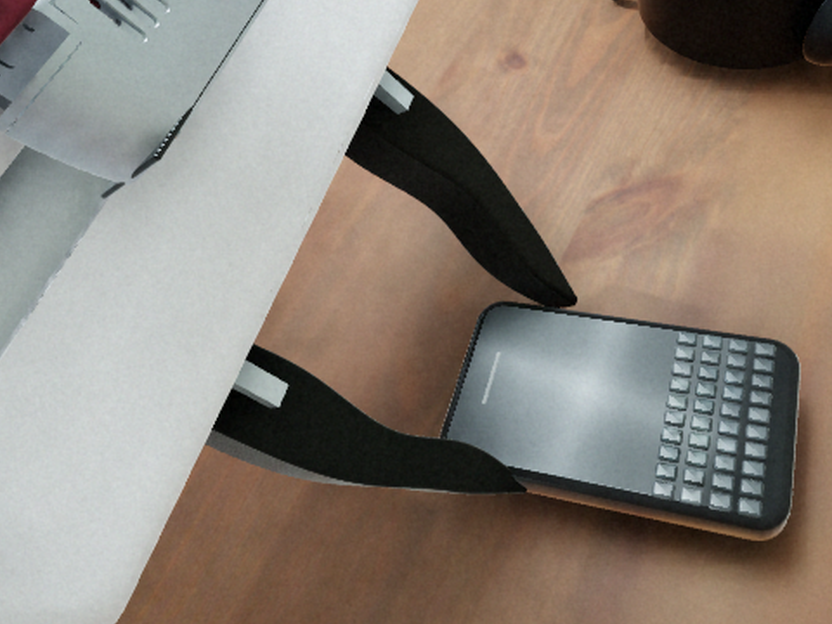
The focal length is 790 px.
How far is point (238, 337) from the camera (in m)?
0.16
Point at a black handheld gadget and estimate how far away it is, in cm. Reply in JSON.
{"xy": [624, 432], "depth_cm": 22.4}
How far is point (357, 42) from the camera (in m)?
0.20
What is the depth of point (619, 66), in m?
0.35
